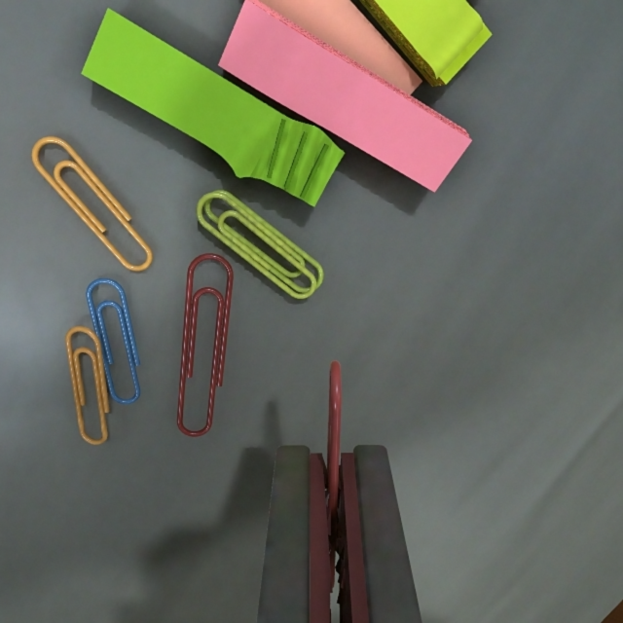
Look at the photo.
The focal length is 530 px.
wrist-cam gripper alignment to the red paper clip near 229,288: 2.2 cm to the left, 1.3 cm up.
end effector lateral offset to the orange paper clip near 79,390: 5.9 cm to the left.
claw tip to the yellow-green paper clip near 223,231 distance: 5.8 cm.
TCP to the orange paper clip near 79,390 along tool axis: 3.6 cm.
